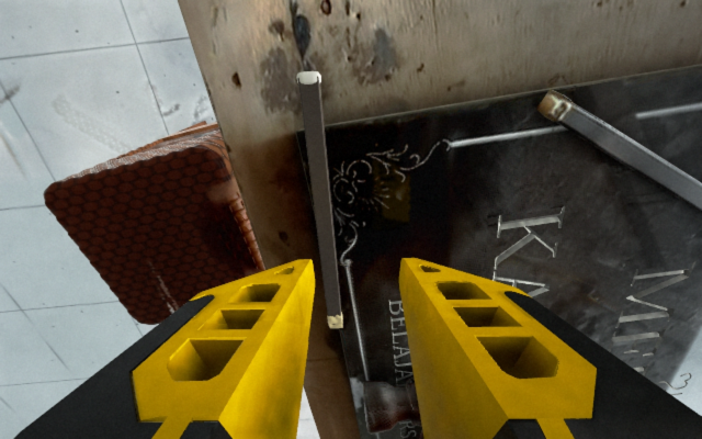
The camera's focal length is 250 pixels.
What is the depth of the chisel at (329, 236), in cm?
12.4
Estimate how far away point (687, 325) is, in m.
0.16
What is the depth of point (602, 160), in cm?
11.7
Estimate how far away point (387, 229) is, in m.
0.13
